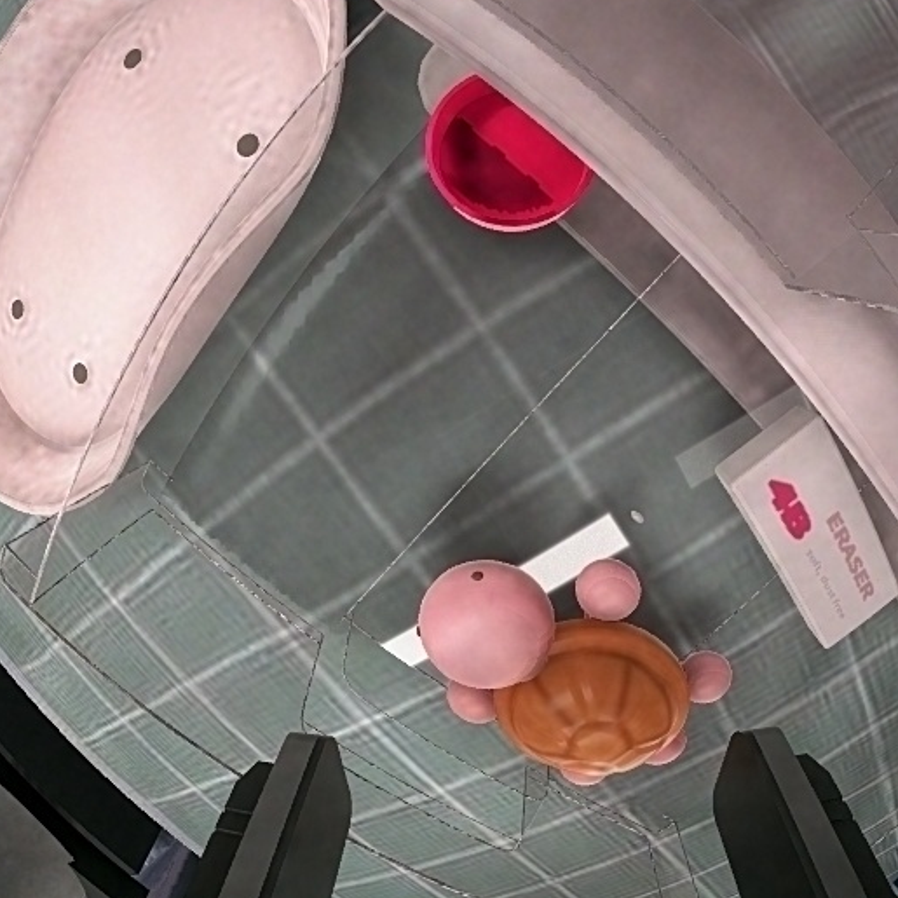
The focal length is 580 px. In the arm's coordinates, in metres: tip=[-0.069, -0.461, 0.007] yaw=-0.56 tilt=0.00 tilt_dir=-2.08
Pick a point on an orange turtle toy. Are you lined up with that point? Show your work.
Orange turtle toy: pixel (530, 668)
Going straight down, the gripper lands at: (529, 656)
Gap right in the image ≈ 0.000 m
Gap up in the image ≈ -0.004 m
Image right, in the arm's axes = (cos(yaw), sin(yaw)) = (cos(-0.56), sin(-0.56)) = (0.847, -0.531)
Image up, in the arm's axes = (-sin(yaw), cos(yaw)) = (0.531, 0.847)
Move = gap right * image right + gap up * image up = 0.000 * (0.847, -0.531) + (-0.004) * (0.531, 0.847) = (-0.002, -0.003) m
Goal = tip + move = (-0.069, -0.461) + (-0.002, -0.003) = (-0.071, -0.464) m
Length of the move = sqrt((-0.002)^2 + (-0.003)^2) = 0.004 m
Lined up (within 0.02 m)? 0.004 < 0.02, so yes
